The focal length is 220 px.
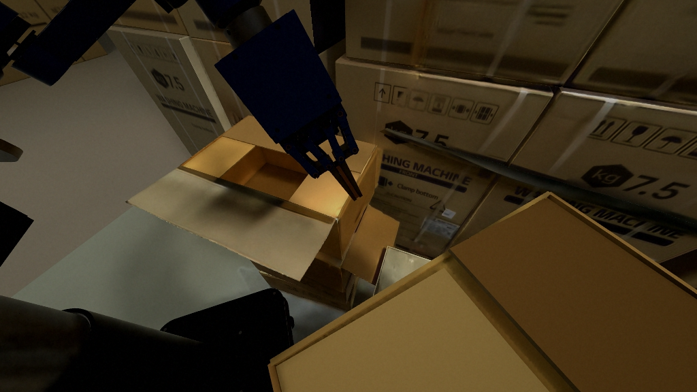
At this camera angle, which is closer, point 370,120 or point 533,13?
point 533,13

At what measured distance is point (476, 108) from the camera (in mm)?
648

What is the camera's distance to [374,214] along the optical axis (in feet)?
2.849

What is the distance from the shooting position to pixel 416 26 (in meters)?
0.584

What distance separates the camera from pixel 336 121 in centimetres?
23.5

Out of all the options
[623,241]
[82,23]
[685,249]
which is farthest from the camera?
[685,249]

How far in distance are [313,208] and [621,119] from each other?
79.2 cm

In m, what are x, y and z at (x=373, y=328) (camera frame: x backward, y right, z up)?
(-0.158, 0.018, -0.096)

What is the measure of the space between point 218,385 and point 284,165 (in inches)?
34.09

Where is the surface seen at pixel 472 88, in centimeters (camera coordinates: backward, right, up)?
(-61.9, 35.1, 30.6)

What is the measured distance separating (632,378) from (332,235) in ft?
1.757

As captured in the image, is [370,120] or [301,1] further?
[370,120]

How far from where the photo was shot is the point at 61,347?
1.160 ft

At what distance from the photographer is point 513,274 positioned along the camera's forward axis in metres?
0.173

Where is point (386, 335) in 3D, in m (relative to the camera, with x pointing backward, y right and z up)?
(-0.155, 0.027, -0.099)

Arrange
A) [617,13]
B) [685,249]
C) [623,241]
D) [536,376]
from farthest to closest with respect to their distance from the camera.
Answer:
[685,249] → [617,13] → [623,241] → [536,376]

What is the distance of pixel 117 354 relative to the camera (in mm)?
428

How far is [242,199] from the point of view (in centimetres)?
57.3

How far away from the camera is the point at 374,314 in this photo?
16.4cm

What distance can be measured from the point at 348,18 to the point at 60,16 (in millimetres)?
596

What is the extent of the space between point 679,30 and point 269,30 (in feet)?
2.497

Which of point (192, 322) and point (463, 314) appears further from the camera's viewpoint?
point (192, 322)

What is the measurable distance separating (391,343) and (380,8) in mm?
751
